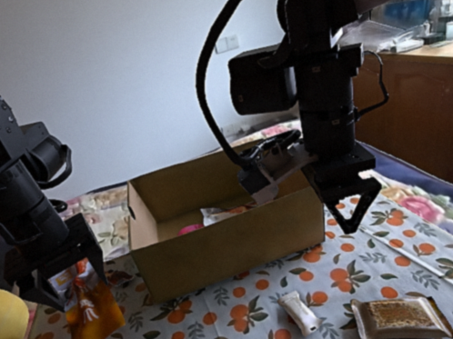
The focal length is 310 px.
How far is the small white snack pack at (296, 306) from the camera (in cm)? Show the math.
Real span ≈ 6.5 cm
Endpoints: (286, 294), (314, 329)
Span in the image = √((314 - 286)² + (329 - 294)²) = 45 px
Distance from the camera = focal length × real span / span in the image = 310 × 6.5 / 45 = 44.8 cm
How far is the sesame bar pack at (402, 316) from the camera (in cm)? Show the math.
Real span ≈ 5.2 cm
Endpoints: (402, 297), (404, 338)
Span in the image = √((404 - 402)² + (338 - 297)²) = 41 px
Distance from the camera = focal length × real span / span in the image = 310 × 5.2 / 41 = 39.3 cm
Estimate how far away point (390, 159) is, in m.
1.203
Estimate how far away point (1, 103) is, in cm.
30.3
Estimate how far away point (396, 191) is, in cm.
103.2
